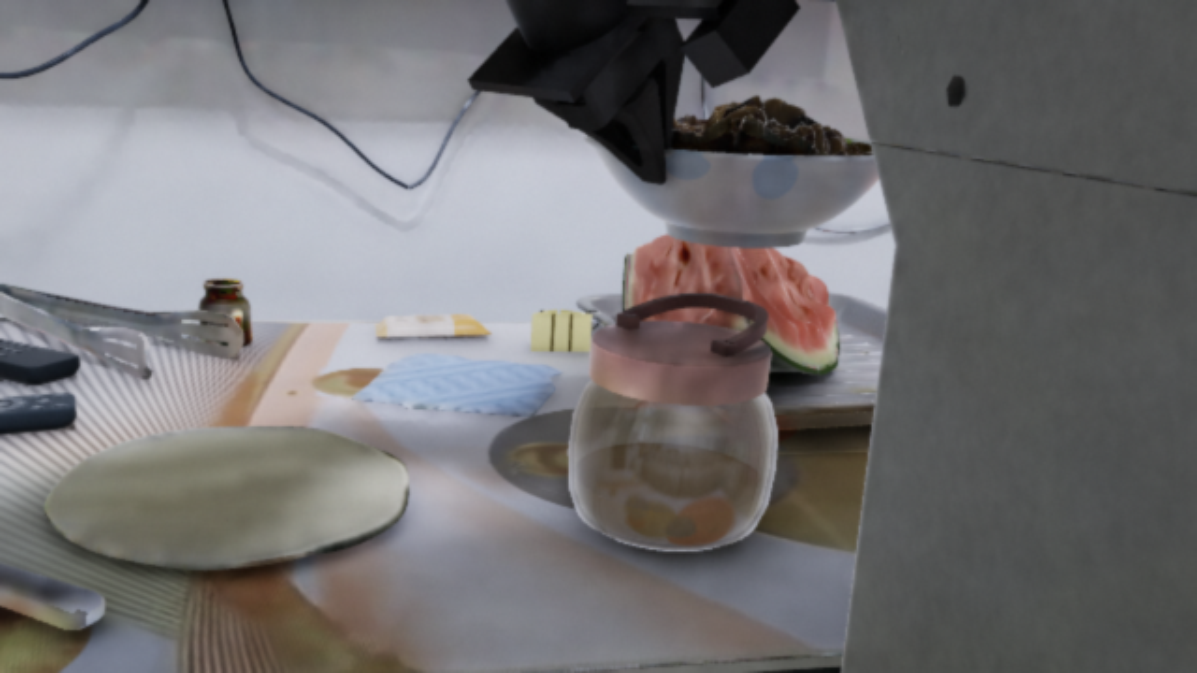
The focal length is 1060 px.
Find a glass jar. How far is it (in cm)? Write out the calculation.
Position in the image: (620, 458)
Edges: (569, 460), (774, 476)
Size in the image = √((774 − 569)² + (476 − 460)²) = 206 px
True size ≈ 10.5 cm
Distance from the camera = focal length × true size ÷ size in the image = 1060 × 10.5 ÷ 206 = 54.0 cm
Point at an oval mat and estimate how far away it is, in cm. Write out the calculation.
Position in the image: (158, 498)
Edges: (47, 498), (407, 498)
Size in the image = 407 − 47 = 360 px
True size ≈ 18.1 cm
Distance from the camera = focal length × true size ÷ size in the image = 1060 × 18.1 ÷ 360 = 53.3 cm
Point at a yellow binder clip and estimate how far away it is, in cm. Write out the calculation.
Position in the image: (550, 339)
Edges: (531, 329), (592, 329)
Size in the image = 592 − 531 = 61 px
True size ≈ 5.2 cm
Distance from the camera = focal length × true size ÷ size in the image = 1060 × 5.2 ÷ 61 = 90.4 cm
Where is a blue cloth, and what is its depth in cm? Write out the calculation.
Position in the image: (429, 384)
Edges: (374, 377), (555, 390)
Size in the image = √((555 − 374)² + (390 − 377)²) = 181 px
True size ≈ 13.5 cm
Distance from the camera = focal length × true size ÷ size in the image = 1060 × 13.5 ÷ 181 = 79.1 cm
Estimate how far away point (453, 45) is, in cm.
106.0
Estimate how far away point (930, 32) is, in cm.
26.7
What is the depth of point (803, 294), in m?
0.891
